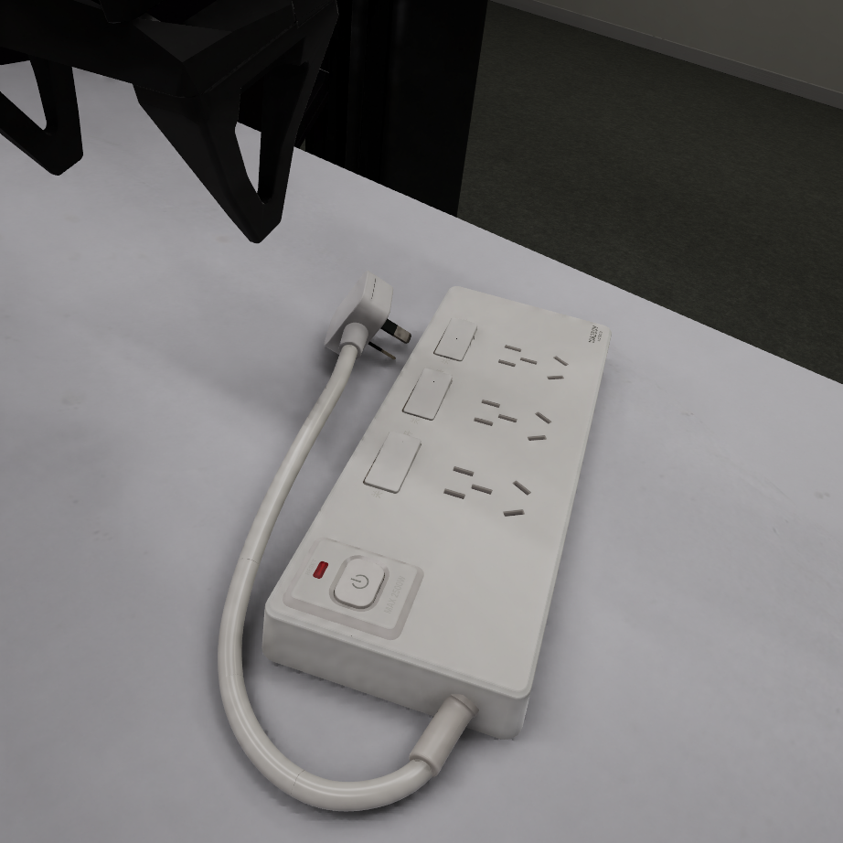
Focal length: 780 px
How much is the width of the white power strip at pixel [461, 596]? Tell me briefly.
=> About 87 millimetres across.
